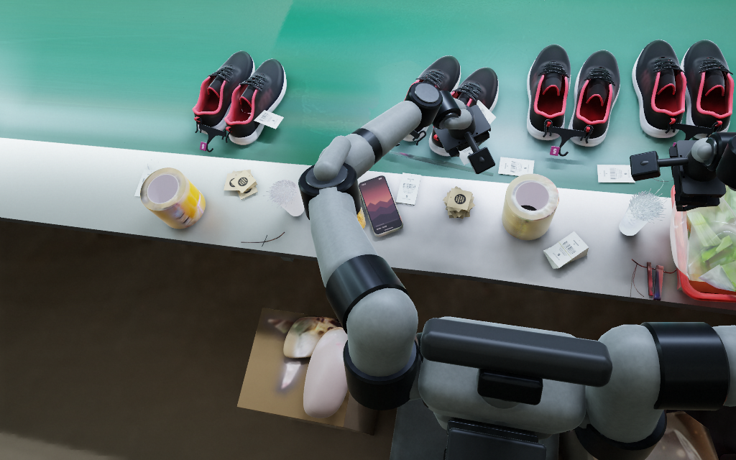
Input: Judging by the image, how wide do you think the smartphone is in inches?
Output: around 2.8 inches
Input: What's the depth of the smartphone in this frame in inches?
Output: around 50.8 inches
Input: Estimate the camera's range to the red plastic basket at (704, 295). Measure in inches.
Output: around 40.4 inches
